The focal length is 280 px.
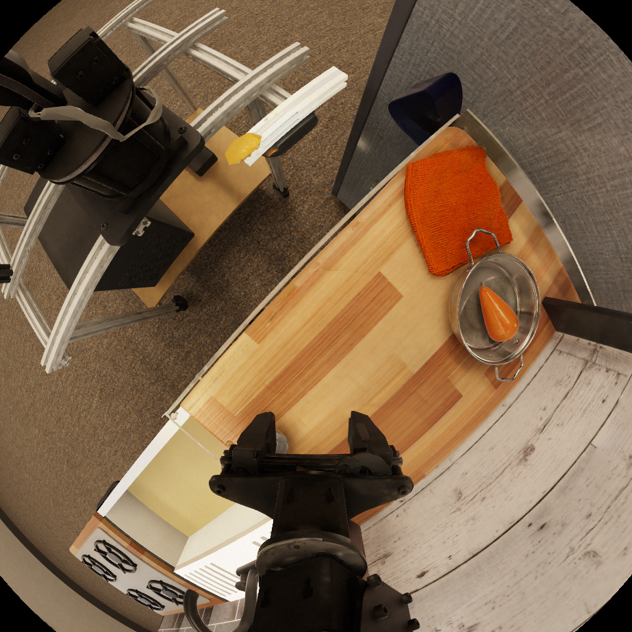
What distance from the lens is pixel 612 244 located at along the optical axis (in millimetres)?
168

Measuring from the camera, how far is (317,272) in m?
0.228

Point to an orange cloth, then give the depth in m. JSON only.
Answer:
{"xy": [435, 207], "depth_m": 0.209}

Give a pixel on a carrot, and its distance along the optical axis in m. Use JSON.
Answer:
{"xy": [495, 307], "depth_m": 0.209}

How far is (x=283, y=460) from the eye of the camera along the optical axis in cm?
13.4

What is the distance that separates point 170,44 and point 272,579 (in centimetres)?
46.1

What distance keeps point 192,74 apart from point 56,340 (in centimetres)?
97.5

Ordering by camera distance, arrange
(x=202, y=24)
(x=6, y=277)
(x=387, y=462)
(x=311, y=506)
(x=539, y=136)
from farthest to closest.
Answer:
(x=6, y=277)
(x=202, y=24)
(x=539, y=136)
(x=387, y=462)
(x=311, y=506)

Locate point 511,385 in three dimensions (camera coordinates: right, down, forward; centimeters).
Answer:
(20.9, 7.4, 24.4)

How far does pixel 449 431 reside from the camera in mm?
249

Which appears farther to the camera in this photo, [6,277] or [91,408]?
[91,408]

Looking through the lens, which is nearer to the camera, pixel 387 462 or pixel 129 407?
pixel 387 462

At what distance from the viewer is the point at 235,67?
22.1 centimetres

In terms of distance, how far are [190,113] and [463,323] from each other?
0.963 m

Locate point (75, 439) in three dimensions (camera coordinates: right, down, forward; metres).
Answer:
(-1.055, 0.538, 0.824)

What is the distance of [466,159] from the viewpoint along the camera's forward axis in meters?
0.203

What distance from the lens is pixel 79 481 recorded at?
2.817ft

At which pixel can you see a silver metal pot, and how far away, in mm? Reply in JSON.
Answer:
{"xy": [465, 317], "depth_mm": 233}

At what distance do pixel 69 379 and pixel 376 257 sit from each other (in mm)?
1208

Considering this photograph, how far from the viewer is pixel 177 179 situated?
548 mm
